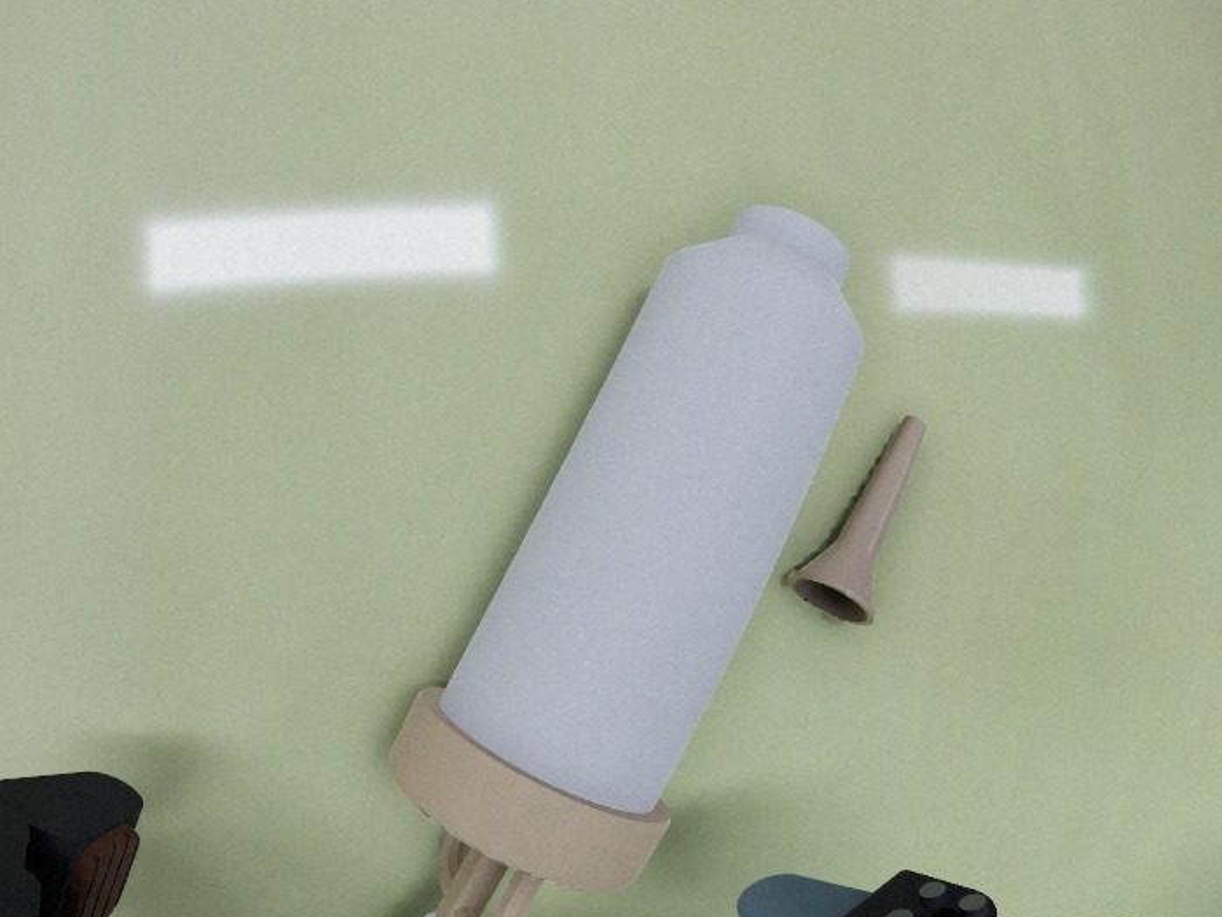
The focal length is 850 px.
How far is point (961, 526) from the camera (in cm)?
20.6
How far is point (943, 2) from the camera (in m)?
0.200
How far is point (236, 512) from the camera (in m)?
0.171
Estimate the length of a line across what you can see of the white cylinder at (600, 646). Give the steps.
Actual span ≈ 4.3 cm
Edges: (499, 588), (706, 706)
Apparent span = sqrt((706 - 499)^2 + (706 - 588)^2) = 238 px
